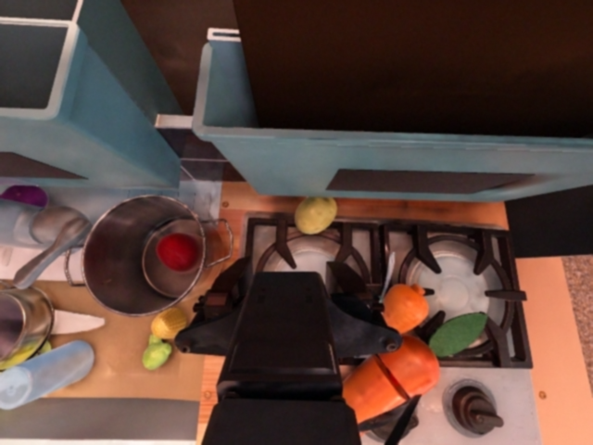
Input: What's the range from the camera to the yellow oval food at pixel column 319, row 217? Round it.
Output: About 8 inches
Input: Give me the range from the camera to the knob at pixel column 477, row 422. Round it.
Output: About 7 inches
Input: what depth is the red toy vegetable at pixel column 183, row 254 at
Round it.
Output: About 8 inches
Input: Compute the depth of the silver metal pot at pixel column 131, row 262 in camera coordinates. Round it.
Output: About 9 inches
Input: What is the distance between the camera and the surface at column 494, row 400? Round it.
Output: About 8 inches
